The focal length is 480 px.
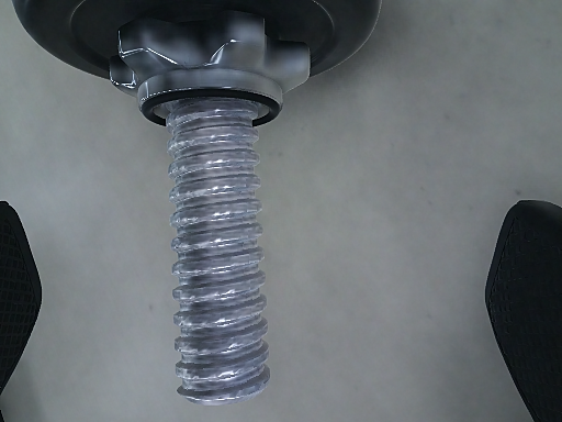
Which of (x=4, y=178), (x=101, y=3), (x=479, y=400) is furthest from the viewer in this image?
(x=4, y=178)

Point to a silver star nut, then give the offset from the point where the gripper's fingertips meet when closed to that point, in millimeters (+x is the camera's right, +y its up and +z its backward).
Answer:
(226, 70), offset (-10, 39, -29)

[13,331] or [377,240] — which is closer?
[13,331]

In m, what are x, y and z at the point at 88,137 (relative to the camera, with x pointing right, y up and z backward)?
(-0.102, 0.039, -0.252)

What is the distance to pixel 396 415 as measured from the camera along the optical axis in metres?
0.143

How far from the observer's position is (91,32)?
0.121m

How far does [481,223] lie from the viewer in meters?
0.129

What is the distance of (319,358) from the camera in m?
0.160

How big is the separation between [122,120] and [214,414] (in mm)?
143

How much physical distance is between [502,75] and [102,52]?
110 millimetres

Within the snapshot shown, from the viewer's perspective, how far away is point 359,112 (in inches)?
6.00

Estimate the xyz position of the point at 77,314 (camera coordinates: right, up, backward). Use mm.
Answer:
(-110, -56, -257)

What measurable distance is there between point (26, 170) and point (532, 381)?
30.3 cm

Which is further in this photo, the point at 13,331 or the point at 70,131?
the point at 70,131

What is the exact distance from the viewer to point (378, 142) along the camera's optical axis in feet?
0.486

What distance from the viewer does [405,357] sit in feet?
0.465

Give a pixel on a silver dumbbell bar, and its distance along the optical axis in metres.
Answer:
[232,278], 0.116 metres

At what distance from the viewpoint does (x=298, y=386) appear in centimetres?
16.6
